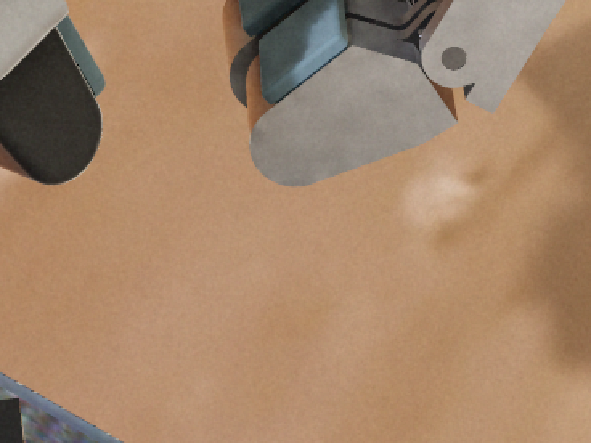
The real-world distance between the spot at pixel [442, 7] and the spot at pixel [352, 114] is approximately 0.9 inches.
The z-distance from the camera to the spot at pixel [330, 26] is 23.2 inches.
The depth of the spot at pixel [358, 92] is 23.1 inches.
The straight-line distance between the spot at pixel [336, 97] and the spot at pixel [330, 26] is 0.4 inches.
